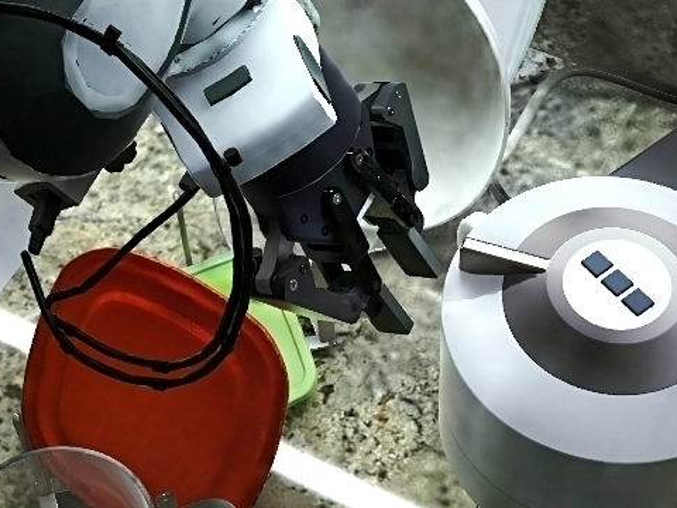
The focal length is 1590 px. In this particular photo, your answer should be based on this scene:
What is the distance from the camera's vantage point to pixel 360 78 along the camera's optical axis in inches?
40.41

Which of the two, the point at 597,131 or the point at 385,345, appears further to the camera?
the point at 597,131

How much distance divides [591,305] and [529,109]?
0.465 metres

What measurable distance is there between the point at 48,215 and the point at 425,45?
34.1 cm

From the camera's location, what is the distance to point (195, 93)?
0.655m

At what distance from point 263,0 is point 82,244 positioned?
0.430m

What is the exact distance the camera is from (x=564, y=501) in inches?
26.14

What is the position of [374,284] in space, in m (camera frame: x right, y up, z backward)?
(0.018, -0.015, -0.782)

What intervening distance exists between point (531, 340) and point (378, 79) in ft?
1.332

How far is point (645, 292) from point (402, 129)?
189 mm

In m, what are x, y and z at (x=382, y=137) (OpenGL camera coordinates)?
(0.023, 0.059, -0.808)

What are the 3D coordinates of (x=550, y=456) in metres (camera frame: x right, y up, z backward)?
(0.085, -0.081, -0.637)

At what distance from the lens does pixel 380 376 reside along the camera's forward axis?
98.9 cm

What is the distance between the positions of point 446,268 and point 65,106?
0.498m

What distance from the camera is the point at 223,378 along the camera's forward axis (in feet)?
2.869

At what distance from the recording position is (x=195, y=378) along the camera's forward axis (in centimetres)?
65.9

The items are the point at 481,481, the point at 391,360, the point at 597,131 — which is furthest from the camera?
the point at 597,131

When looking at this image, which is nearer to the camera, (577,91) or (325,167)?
(325,167)

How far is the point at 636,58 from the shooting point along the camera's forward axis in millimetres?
1088

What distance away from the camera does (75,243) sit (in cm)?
105.5

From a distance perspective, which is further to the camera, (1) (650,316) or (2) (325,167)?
(2) (325,167)

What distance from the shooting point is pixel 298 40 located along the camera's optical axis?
2.144ft

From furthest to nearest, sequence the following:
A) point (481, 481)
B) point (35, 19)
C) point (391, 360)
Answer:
1. point (391, 360)
2. point (481, 481)
3. point (35, 19)
